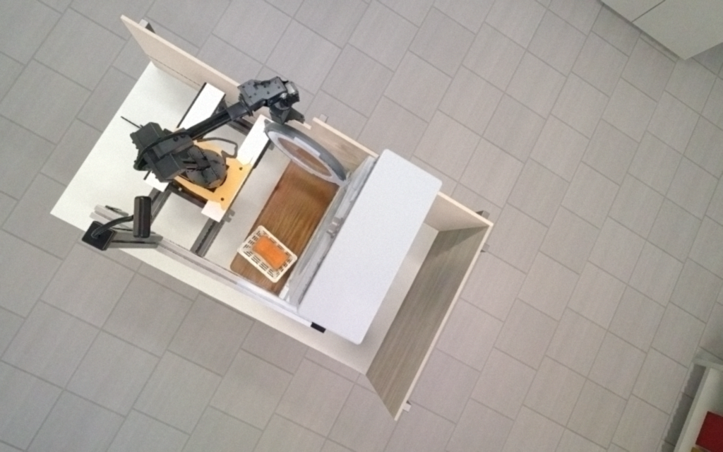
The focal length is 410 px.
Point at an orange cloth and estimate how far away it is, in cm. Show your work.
Position in the image: (267, 247)
Endpoints: (257, 241), (283, 264)
Size in the image = √((283 − 257)² + (264 − 241)²) = 35 px
True size ≈ 10.1 cm
Depth = focal length × true size / size in the image = 410 × 10.1 / 35 = 118.3 cm
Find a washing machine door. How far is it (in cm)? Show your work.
Position in the image: (317, 157)
Endpoints: (264, 122), (348, 182)
Size in the image = √((348 − 264)² + (182 − 122)²) = 103 px
True size ≈ 26.2 cm
Depth = focal length × true size / size in the image = 410 × 26.2 / 103 = 104.3 cm
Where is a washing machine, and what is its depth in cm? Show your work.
Position in the image: (404, 197)
Endpoints: (319, 325), (405, 159)
Size in the image = √((405 − 319)² + (325 − 159)²) = 187 px
True size ≈ 37.6 cm
Depth = focal length × true size / size in the image = 410 × 37.6 / 187 = 82.4 cm
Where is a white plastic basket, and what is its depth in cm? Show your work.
Position in the image: (261, 232)
Endpoints: (248, 237), (286, 271)
Size in the image = √((286 − 248)² + (271 − 237)²) = 51 px
True size ≈ 14.8 cm
Depth = focal length × true size / size in the image = 410 × 14.8 / 51 = 119.0 cm
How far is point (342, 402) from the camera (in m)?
2.12
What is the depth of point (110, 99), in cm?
200.4
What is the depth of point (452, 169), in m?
2.31
